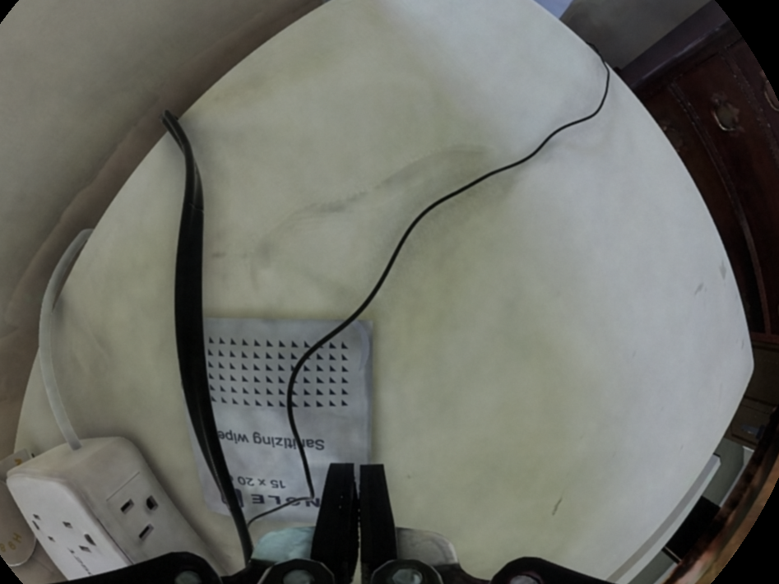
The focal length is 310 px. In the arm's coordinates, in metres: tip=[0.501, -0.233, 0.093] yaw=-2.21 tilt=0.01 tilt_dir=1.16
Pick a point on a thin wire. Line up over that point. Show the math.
Thin wire: pixel (429, 207)
Where the gripper would land: (360, 463)
Error right in the picture ≈ 0.021 m
Error up in the picture ≈ 0.083 m
Picture right, in the arm's axes = (cos(yaw), sin(yaw)) = (cos(-2.21), sin(-2.21)) = (-0.597, -0.803)
Picture up, in the arm's axes = (-sin(yaw), cos(yaw)) = (0.803, -0.597)
Move = error right × picture right + error up × picture up = 0.021 × (-0.597, -0.803) + 0.083 × (0.803, -0.597) = (0.054, -0.066) m
New position = tip + move = (0.501, -0.233) + (0.054, -0.066) = (0.555, -0.299) m
Length of the move = √(0.054² + (-0.066)²) = 0.085 m
Already lined up (within 0.02 m)? 0.085 ≥ 0.02, so no
